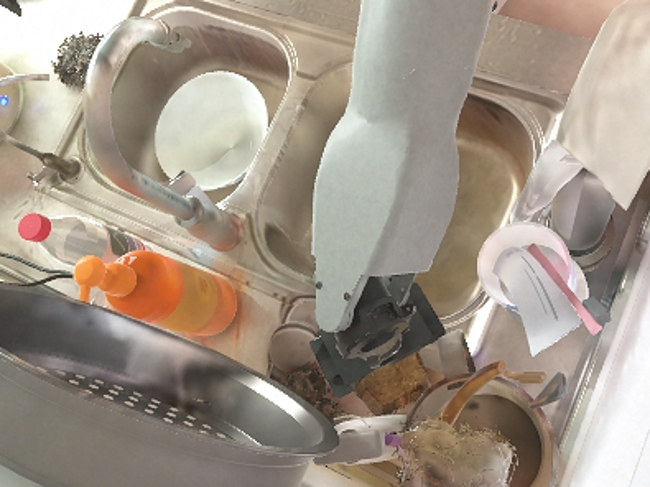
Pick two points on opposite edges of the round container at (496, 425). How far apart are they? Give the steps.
True size ≈ 13.3 cm
Edges: (406, 414), (552, 432)
Apparent size = √((552 − 406)² + (432 − 414)²) = 147 px
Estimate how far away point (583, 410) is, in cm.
68.9
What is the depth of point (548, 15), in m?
1.72
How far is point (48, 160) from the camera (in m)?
0.94
